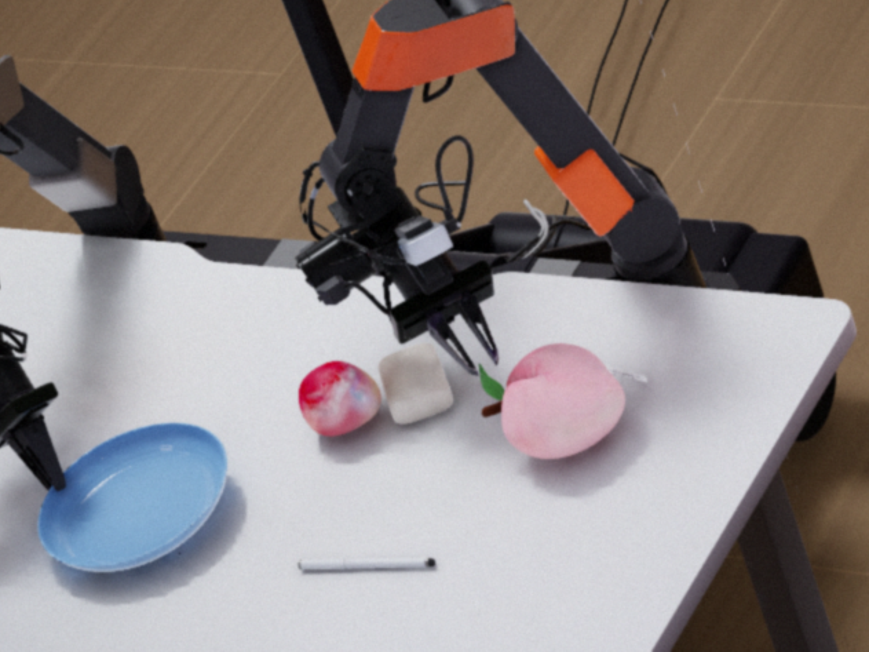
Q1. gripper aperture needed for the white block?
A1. 6 cm

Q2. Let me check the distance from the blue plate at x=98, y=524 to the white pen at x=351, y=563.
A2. 30 cm

